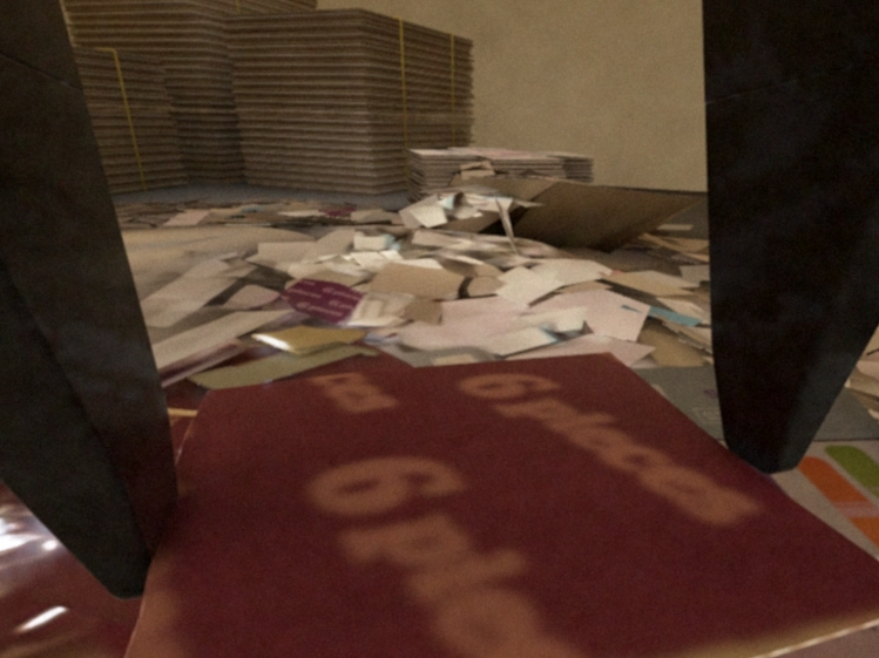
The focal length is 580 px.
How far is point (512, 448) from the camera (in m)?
0.08
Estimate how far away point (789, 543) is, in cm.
6.3
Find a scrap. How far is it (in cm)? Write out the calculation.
Location: (303, 337)
Edge pixels: (257, 340), (359, 340)
Span in the image = 359 - 257 = 102 px
True span ≈ 8.3 cm
Distance from the camera = focal length × true span / span in the image = 580 × 8.3 / 102 = 47.2 cm
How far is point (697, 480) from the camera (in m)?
0.08
